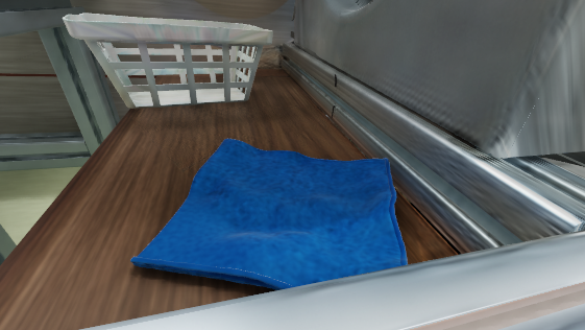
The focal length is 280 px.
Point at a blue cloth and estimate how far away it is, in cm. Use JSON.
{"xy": [278, 192], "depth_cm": 13.9}
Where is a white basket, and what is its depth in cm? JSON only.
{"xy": [99, 25], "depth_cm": 18.8}
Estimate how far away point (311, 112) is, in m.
0.269
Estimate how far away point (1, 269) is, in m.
0.098
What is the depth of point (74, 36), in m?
0.186
